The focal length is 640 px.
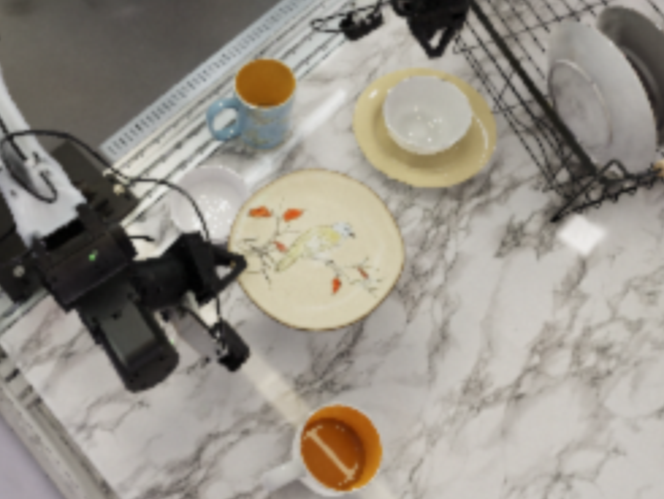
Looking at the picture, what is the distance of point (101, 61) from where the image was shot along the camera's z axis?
969 mm

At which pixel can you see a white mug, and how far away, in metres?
(332, 456), 0.787 metres

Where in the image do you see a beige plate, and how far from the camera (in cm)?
[340,237], 77.4 cm

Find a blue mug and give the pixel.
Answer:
(261, 123)

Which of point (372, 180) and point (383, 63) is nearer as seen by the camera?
point (372, 180)

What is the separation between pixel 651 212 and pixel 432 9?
43.3 cm

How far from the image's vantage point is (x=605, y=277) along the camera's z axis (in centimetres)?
92.3

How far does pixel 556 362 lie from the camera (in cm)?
87.4

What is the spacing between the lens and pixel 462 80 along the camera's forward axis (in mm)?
981

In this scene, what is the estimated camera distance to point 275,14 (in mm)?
1033

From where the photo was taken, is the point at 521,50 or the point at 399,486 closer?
the point at 399,486

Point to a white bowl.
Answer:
[434, 123]

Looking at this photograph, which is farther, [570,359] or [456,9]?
[570,359]

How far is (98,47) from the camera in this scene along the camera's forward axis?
97.8cm

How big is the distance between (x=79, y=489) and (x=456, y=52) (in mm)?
807

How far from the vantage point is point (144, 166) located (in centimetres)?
90.8

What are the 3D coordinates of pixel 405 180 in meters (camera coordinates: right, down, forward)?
(0.095, -0.096, 0.911)

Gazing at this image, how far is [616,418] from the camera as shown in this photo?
2.813ft

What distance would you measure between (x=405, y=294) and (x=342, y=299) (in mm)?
160

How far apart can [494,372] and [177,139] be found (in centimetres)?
53.1

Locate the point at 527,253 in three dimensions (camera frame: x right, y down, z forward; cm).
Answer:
(25.1, 0.3, 92.4)
